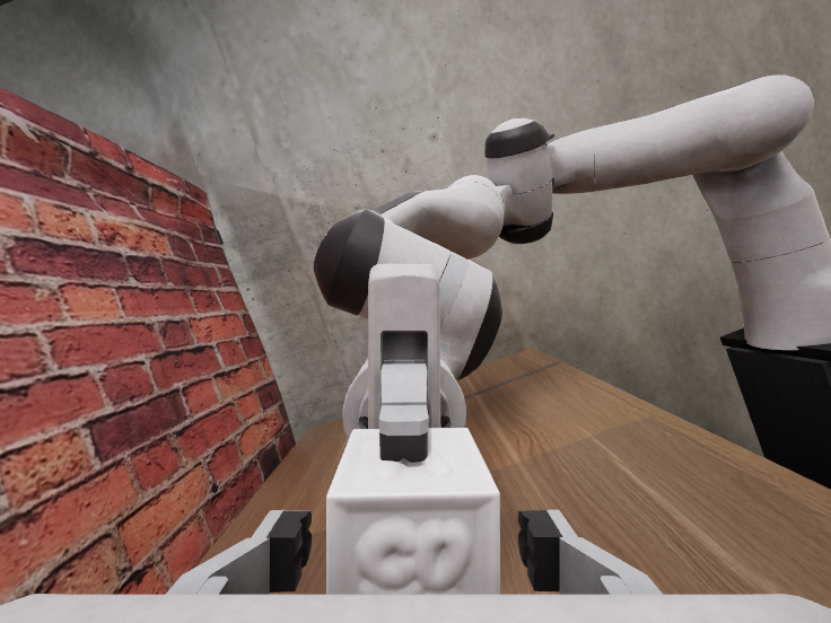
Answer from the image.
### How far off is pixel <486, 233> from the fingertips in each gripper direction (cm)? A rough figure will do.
right by 10, then up by 18, then forward by 35

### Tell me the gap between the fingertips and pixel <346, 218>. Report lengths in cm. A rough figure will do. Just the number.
25

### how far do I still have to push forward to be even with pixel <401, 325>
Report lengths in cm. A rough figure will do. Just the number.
4

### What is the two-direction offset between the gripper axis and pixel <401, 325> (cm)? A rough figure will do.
left by 1, then up by 7

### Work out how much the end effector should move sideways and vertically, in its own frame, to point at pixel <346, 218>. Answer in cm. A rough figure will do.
left by 6, then up by 16

